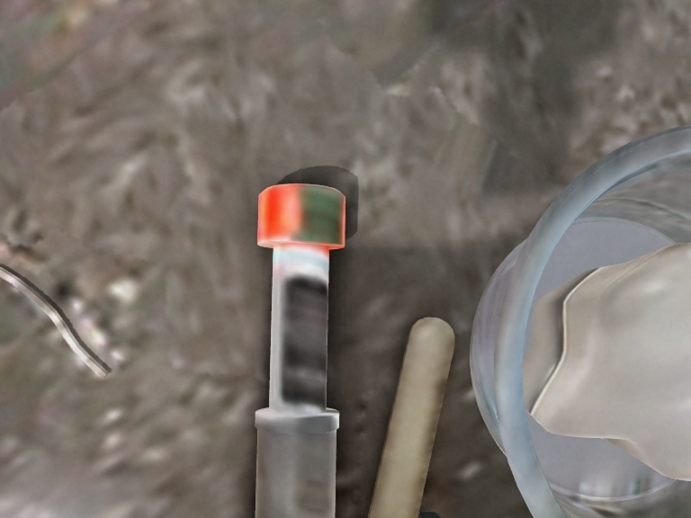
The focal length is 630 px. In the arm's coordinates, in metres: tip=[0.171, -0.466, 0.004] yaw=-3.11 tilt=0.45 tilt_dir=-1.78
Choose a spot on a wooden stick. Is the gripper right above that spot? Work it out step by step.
Wooden stick: at (424, 399)
Going straight down, the gripper lands at: (319, 499)
Offset right in the picture ≈ 0.026 m
Offset up in the picture ≈ 0.019 m
Picture right, in the arm's axes = (cos(yaw), sin(yaw)) = (cos(-3.11), sin(-3.11)) = (-1.000, -0.032)
Picture up, in the arm's axes = (-sin(yaw), cos(yaw)) = (0.032, -1.000)
Move = offset right · picture right + offset up · picture up = 0.026 · (-1.000, -0.032) + 0.019 · (0.032, -1.000) = (-0.025, -0.020) m
Target = tip + move = (0.171, -0.466) + (-0.025, -0.020) = (0.146, -0.486) m
Length of the move = √((-0.025)² + (-0.020)²) = 0.032 m
Lined up (within 0.02 m)? 0.032 ≥ 0.02, so no
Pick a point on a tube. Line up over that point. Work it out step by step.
Tube: at (305, 236)
Going straight down, the gripper lands at: (319, 499)
Offset right in the picture ≈ -0.004 m
Offset up in the picture ≈ 0.055 m
Picture right, in the arm's axes = (cos(yaw), sin(yaw)) = (cos(-3.11), sin(-3.11)) = (-1.000, -0.032)
Picture up, in the arm's axes = (-sin(yaw), cos(yaw)) = (0.032, -1.000)
Move = offset right · picture right + offset up · picture up = -0.004 · (-1.000, -0.032) + 0.055 · (0.032, -1.000) = (0.006, -0.055) m
Target = tip + move = (0.171, -0.466) + (0.006, -0.055) = (0.177, -0.521) m
Length of the move = √(0.006² + (-0.055)²) = 0.055 m
Lined up before moving (within 0.02 m)? 0.055 ≥ 0.02, so no
